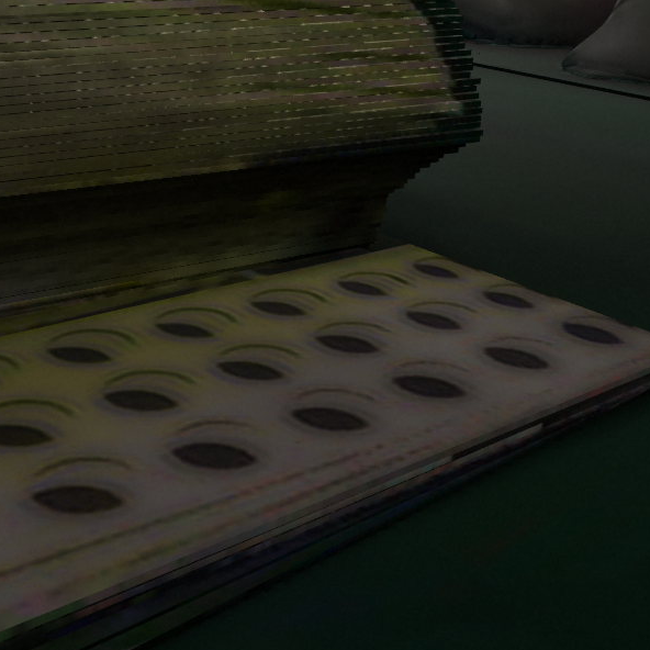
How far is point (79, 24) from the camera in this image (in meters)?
0.24

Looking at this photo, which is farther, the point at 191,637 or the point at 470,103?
the point at 470,103

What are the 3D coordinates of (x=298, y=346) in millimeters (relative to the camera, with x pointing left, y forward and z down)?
(7, 252, 5)

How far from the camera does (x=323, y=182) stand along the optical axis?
0.31 metres

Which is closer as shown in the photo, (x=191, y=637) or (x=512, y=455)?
(x=191, y=637)

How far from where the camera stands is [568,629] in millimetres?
168

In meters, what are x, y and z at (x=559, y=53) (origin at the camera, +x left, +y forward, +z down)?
(-0.204, 0.911, -0.236)

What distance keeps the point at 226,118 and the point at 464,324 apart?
82 millimetres

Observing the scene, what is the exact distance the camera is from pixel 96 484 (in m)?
0.19

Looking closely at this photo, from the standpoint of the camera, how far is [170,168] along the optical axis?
260 mm

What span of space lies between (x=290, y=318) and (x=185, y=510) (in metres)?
0.10

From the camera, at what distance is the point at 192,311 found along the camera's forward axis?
270mm

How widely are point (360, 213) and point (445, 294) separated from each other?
0.180 feet

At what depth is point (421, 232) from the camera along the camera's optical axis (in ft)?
1.27

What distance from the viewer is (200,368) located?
0.24 meters

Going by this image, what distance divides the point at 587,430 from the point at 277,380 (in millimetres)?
72

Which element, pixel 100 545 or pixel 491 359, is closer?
pixel 100 545
